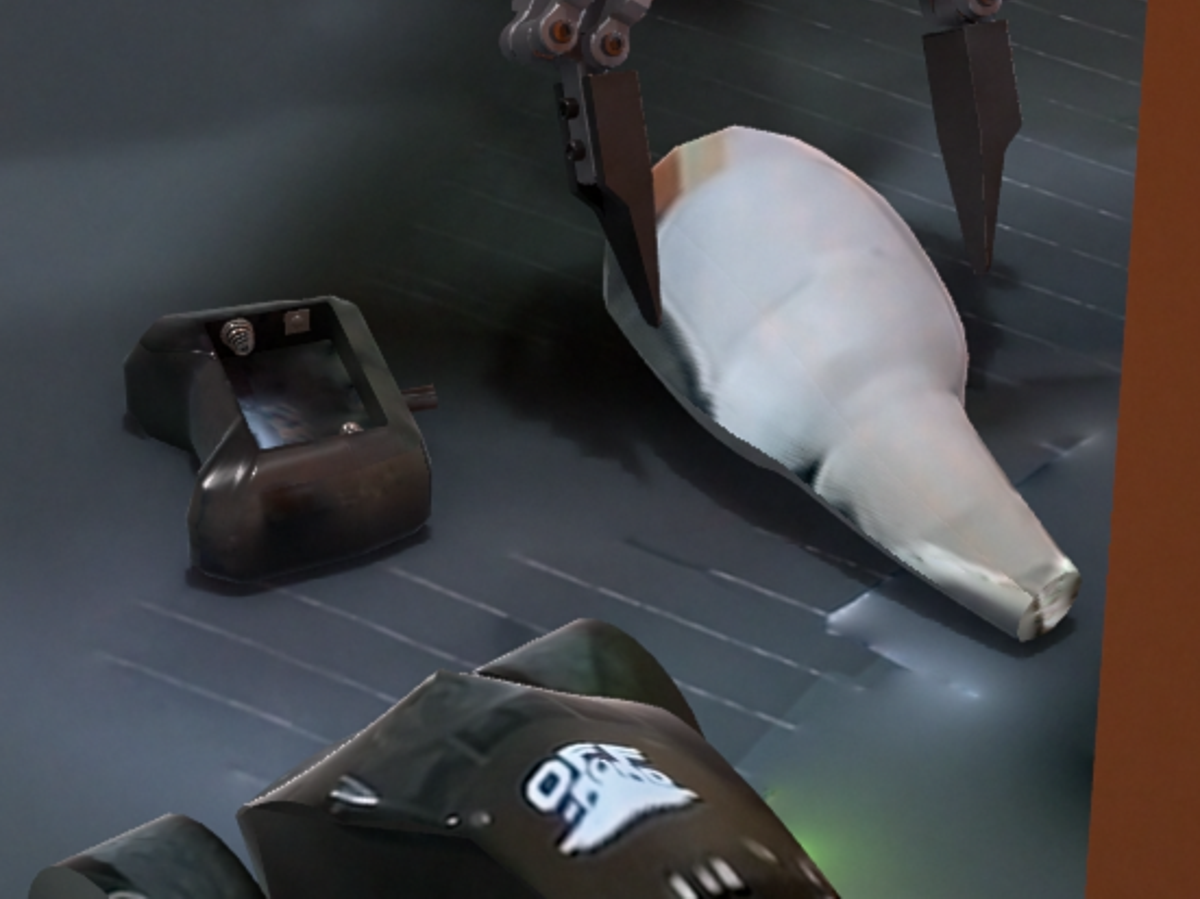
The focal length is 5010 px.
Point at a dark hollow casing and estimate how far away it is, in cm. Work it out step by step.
Pixel: (238, 401)
Edges: (192, 453), (435, 392)
Size in the image = √((435 - 192)² + (453 - 392)²) = 251 px
True size ≈ 6.0 cm
Depth = focal length · true size / size in the image = 5010 · 6.0 / 251 = 119.8 cm
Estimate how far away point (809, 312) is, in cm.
115.9
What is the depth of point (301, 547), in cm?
116.4
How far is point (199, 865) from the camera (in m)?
0.994
